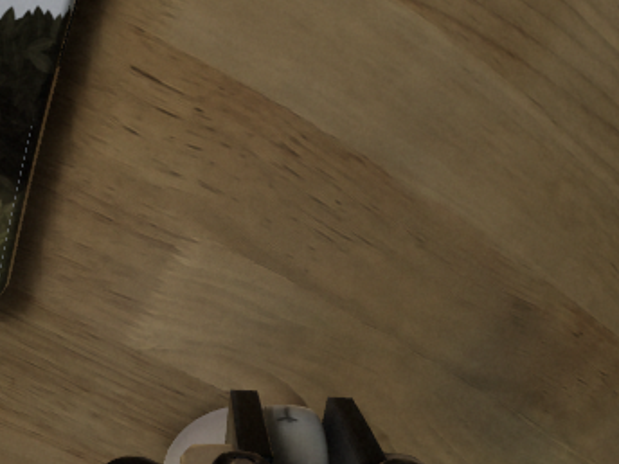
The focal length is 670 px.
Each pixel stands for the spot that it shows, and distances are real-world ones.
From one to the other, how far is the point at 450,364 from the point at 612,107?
0.386ft

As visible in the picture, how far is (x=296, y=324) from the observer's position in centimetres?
24.2

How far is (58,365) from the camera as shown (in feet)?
0.765

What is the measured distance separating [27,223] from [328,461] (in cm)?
13.3

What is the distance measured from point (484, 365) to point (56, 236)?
0.561ft

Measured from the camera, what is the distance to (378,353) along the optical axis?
0.251m

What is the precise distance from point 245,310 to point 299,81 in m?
0.083

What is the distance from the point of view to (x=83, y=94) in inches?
8.10

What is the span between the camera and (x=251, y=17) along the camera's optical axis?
0.207 metres

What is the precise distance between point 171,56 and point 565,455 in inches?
9.36

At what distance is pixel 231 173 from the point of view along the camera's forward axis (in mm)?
222

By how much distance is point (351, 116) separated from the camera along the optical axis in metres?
0.222

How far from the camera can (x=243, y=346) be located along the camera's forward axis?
24.2 centimetres

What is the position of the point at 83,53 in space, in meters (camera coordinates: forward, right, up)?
(0.202, -0.070, 0.059)

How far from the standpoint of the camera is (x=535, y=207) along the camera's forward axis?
24.2cm

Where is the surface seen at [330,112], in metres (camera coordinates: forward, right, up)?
(0.220, 0.007, 0.040)

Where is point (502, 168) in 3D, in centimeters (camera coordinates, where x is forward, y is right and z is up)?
(23.5, 7.0, 2.4)
